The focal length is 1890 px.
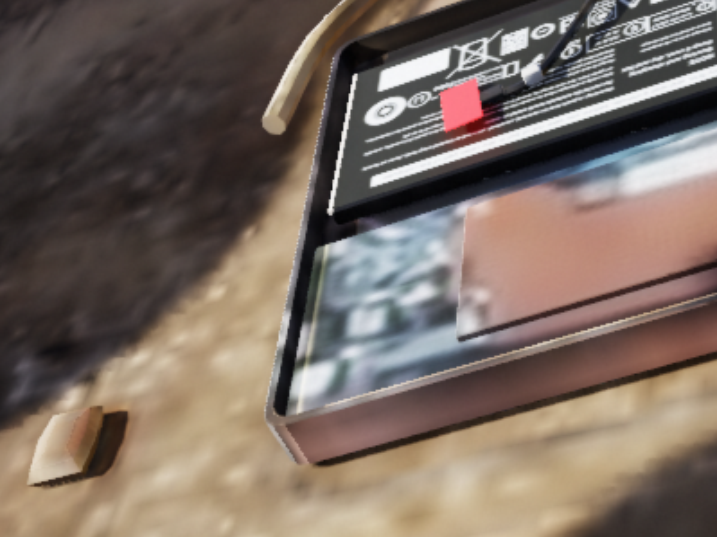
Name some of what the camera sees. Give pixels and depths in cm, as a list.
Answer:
- tan chunk [79,430]: 61.5 cm
- long thin stick [283,115]: 69.8 cm

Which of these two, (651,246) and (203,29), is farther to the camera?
(203,29)

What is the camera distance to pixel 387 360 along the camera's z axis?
21.86 inches

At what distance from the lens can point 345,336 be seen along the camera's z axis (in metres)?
0.573

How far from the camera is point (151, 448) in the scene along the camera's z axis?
1.976ft

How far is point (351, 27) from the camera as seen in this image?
0.767 meters

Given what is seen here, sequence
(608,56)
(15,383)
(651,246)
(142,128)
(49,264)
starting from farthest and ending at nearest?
(142,128)
(49,264)
(15,383)
(608,56)
(651,246)

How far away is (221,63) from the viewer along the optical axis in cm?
79.4

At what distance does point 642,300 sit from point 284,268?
16.3 cm

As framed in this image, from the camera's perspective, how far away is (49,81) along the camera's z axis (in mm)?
858

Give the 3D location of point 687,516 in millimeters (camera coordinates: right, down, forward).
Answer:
(83, 63, 476)

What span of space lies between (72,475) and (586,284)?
181 millimetres

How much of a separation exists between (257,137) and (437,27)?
0.272ft

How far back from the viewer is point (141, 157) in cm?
76.1

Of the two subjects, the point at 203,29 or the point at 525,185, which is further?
the point at 203,29

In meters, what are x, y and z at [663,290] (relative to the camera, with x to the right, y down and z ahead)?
(0.085, 0.006, 0.523)

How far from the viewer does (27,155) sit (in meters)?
0.809

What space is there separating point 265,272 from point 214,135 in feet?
0.364
